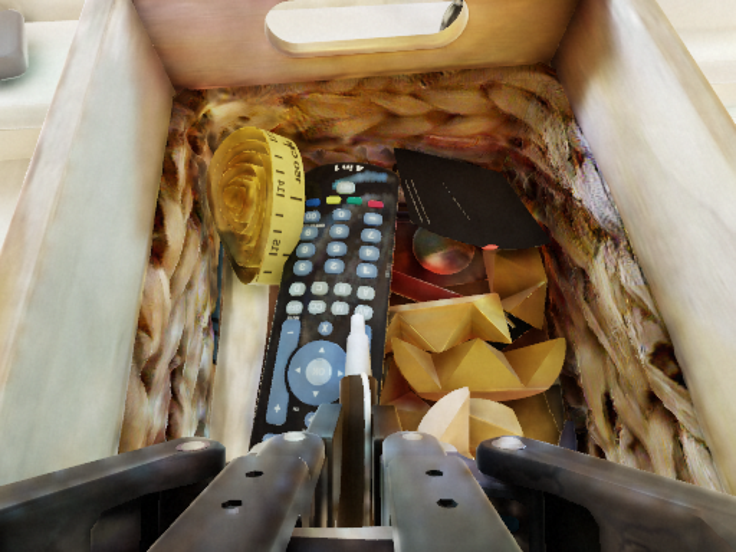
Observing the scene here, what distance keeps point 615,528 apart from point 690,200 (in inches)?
4.22

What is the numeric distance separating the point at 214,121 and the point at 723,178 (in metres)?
0.194

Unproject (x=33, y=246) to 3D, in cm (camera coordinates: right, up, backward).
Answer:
(-7.8, 0.7, -10.1)

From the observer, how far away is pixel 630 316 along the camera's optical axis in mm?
152

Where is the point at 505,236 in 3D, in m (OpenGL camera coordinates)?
(0.063, 0.018, -0.199)

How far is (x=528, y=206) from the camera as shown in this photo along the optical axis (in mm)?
223

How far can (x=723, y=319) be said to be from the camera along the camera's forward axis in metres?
0.120

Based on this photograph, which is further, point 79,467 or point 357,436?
point 357,436

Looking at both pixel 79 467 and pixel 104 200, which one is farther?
pixel 104 200

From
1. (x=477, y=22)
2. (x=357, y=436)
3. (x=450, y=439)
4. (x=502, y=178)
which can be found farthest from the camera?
(x=502, y=178)

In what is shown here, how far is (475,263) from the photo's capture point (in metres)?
0.226

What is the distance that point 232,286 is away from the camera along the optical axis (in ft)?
0.666

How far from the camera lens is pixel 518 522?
7.5cm

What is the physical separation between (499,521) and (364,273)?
0.466 feet

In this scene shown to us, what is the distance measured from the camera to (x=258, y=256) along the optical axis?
0.627ft

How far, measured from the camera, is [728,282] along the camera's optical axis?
0.118 metres

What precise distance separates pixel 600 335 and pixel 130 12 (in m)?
0.214
